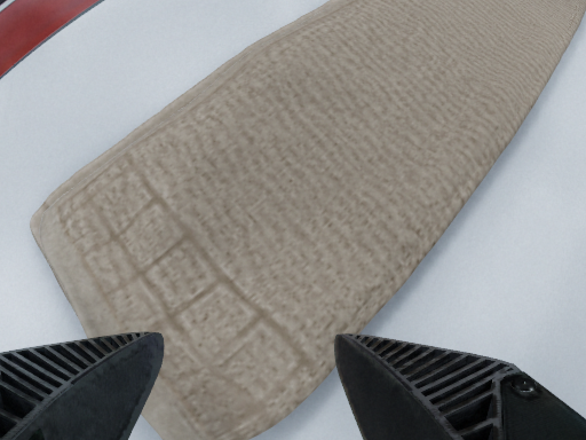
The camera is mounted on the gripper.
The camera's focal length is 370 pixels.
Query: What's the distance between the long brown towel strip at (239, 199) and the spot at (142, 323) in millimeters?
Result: Approx. 75 millimeters
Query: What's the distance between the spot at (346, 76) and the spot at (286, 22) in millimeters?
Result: Approx. 78 millimeters
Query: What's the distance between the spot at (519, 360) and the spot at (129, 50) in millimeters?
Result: Approx. 321 millimeters
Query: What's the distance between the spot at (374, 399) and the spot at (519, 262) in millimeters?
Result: Approx. 154 millimeters
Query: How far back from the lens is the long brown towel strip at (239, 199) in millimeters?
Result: Approx. 179 millimeters
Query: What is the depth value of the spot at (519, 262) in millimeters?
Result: Approx. 182 millimeters
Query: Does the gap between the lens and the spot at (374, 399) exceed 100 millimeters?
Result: Nope
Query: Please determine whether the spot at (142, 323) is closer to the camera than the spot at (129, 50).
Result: Yep
